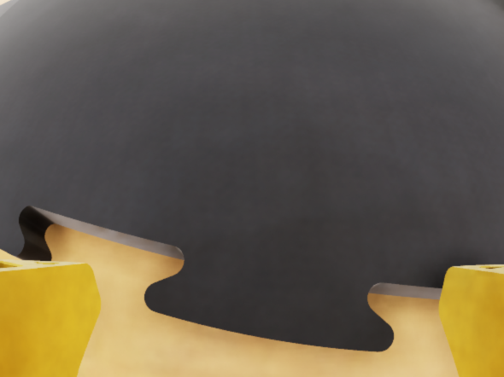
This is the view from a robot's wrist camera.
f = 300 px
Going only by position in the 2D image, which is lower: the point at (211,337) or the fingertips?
the point at (211,337)

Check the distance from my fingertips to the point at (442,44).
154 millimetres

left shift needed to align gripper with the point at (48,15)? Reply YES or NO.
YES

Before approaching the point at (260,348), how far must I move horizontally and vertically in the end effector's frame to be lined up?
left by 3 millimetres, down by 31 millimetres

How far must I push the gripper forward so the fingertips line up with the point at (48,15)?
108 millimetres

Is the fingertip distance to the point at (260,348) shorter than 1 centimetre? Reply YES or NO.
NO

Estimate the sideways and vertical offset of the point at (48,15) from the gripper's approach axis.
left by 163 millimetres, up by 127 millimetres

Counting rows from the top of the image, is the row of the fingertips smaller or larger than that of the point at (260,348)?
smaller

